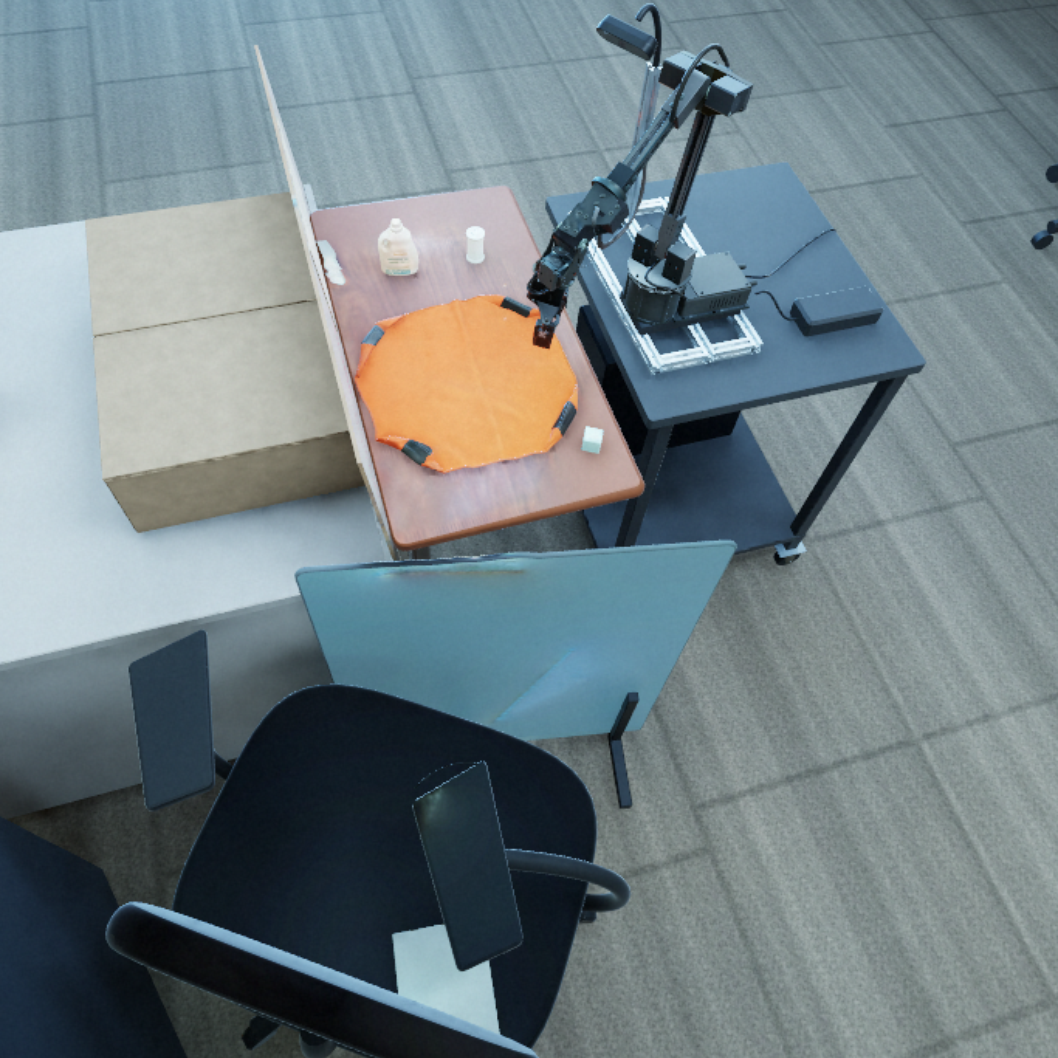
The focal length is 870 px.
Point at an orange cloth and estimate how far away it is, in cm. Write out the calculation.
Location: (485, 361)
Opposite edges: (367, 407), (568, 359)
Size in the image = √((568 - 367)² + (407 - 359)²) = 207 px
Actual size ≈ 30.3 cm
Depth = focal length · actual size / size in the image = 870 · 30.3 / 207 = 127.3 cm
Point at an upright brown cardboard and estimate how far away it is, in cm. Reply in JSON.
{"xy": [338, 369], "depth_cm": 103.7}
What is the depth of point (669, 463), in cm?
196.1
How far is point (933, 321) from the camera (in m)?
2.467
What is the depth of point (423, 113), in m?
2.818
